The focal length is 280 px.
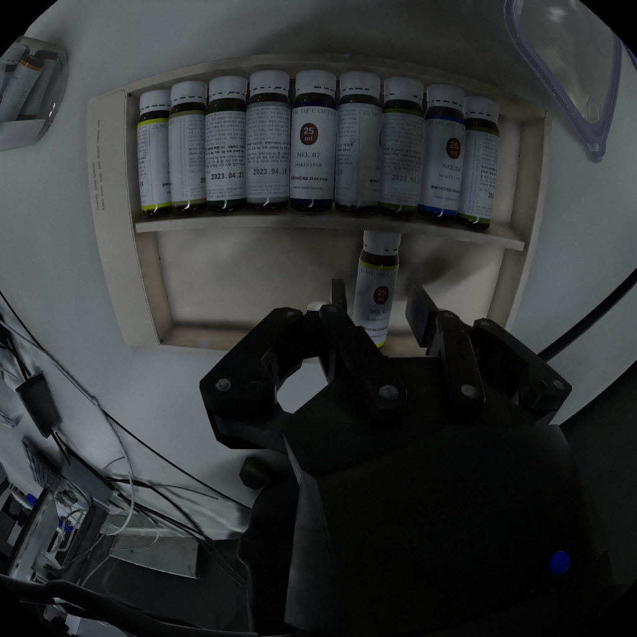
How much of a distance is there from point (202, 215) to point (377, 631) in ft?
0.568

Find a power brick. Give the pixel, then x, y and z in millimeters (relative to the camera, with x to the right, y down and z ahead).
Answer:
(36, 385), at (-388, 93, 243)

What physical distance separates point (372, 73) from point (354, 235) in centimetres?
9.8

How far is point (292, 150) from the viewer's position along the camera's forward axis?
0.424ft

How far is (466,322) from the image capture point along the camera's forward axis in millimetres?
195

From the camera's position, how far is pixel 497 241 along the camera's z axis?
0.461ft

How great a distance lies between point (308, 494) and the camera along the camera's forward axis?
5.2cm

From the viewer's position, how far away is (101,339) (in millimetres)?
220

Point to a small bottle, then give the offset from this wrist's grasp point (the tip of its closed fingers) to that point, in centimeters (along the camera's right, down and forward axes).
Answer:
[383, 271], offset (0.2, -1.2, -1.7)

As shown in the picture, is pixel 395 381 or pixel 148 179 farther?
pixel 148 179

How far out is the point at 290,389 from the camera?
0.234 m

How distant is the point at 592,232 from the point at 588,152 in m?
0.067

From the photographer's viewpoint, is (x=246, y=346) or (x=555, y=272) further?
(x=555, y=272)

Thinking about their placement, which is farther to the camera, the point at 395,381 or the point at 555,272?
the point at 555,272

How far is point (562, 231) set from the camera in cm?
15.5

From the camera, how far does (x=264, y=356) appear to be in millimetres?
95

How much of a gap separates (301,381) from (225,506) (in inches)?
12.95

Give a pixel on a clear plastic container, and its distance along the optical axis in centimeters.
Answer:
(580, 132), 10.3 centimeters

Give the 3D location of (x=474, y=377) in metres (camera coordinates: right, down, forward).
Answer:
(0.050, 0.019, 0.080)

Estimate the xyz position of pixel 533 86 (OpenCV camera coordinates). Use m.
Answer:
(0.147, -0.158, 0.106)
